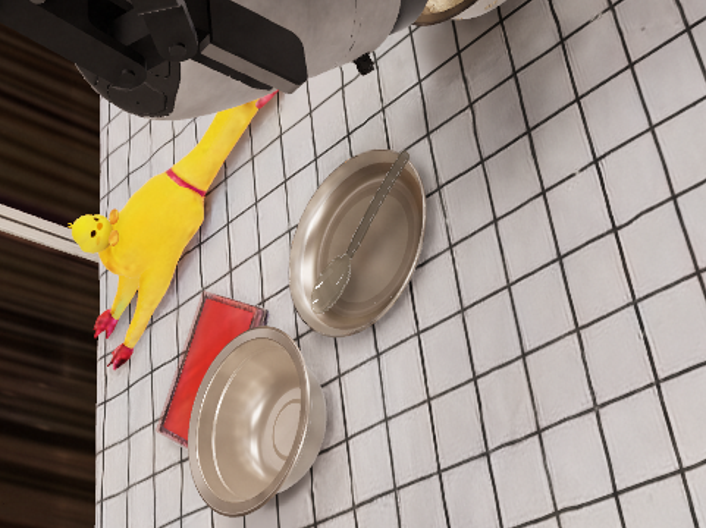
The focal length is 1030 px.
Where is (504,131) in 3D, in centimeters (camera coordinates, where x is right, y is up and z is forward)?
(9.8, 8.6, 67.5)

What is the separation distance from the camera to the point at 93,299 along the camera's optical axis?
1.341m

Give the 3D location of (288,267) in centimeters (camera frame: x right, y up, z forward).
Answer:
(-5.0, -0.3, 80.4)

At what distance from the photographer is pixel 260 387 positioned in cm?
76.8

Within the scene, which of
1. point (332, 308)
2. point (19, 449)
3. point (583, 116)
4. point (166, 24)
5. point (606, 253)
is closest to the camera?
point (166, 24)

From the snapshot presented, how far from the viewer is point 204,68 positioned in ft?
1.484

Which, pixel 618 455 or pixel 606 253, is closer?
pixel 618 455

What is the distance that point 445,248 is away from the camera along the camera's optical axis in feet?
2.240

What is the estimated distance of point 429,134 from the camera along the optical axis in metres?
0.728

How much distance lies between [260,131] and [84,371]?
523 mm

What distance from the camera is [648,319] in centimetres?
55.5

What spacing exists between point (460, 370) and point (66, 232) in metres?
0.850

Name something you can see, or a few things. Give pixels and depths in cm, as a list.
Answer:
- rubber chicken (179, 207): 87.9 cm
- empty silver bowl (235, 424): 76.7 cm
- small yellow chick toy (88, 233): 87.7 cm
- spoon (338, 277): 75.0 cm

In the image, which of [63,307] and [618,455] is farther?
[63,307]

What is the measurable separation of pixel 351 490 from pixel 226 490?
9.9cm

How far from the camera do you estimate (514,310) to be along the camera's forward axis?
62.4cm

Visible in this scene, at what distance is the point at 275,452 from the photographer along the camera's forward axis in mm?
748

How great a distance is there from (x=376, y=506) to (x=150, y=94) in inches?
12.73
